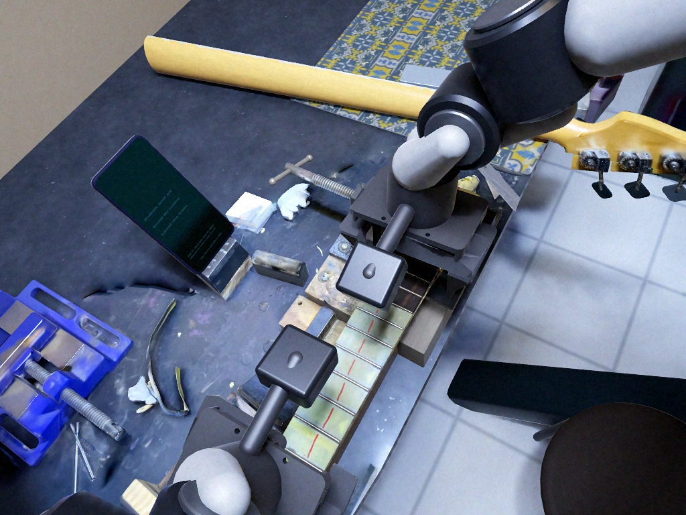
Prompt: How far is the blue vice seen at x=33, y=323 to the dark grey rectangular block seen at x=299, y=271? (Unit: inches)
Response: 12.0

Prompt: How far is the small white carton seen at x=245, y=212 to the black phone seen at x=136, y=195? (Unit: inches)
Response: 6.5

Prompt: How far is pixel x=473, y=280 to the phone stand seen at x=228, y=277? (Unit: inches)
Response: 11.5

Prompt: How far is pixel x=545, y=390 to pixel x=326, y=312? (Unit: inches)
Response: 30.7

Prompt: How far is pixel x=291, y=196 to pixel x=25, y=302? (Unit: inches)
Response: 14.3

